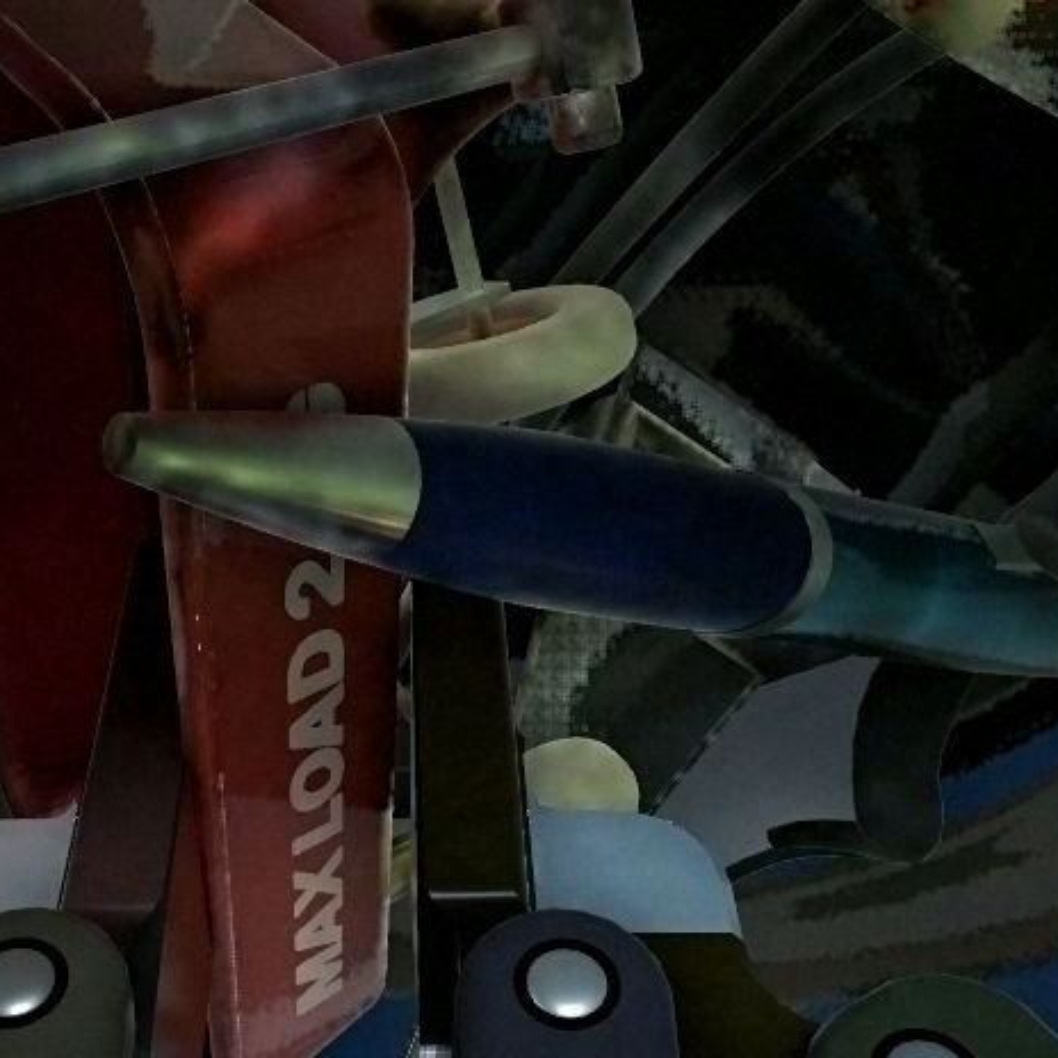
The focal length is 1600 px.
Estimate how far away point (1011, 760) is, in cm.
18.6
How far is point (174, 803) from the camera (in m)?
0.10
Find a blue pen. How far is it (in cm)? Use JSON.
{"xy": [894, 578], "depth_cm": 11.9}
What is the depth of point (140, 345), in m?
0.14
